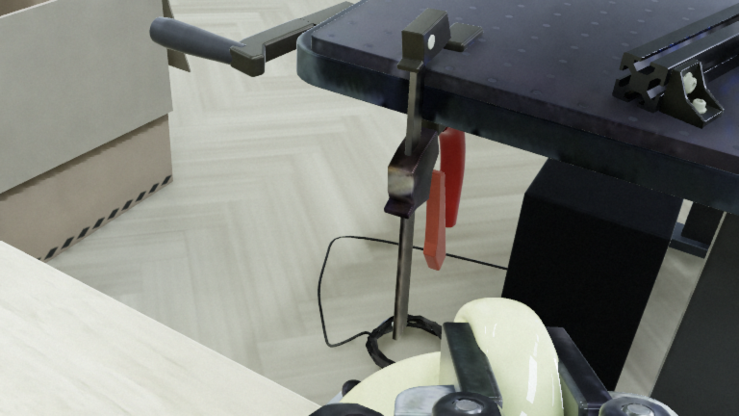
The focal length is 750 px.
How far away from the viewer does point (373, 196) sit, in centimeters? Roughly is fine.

177 centimeters, roughly.

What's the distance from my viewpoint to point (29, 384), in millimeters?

Roughly 341 millimeters from the viewpoint.

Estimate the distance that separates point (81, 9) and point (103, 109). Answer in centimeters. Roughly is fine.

20 centimeters

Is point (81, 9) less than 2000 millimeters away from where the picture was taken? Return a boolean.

True

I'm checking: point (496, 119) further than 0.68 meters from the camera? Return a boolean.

False

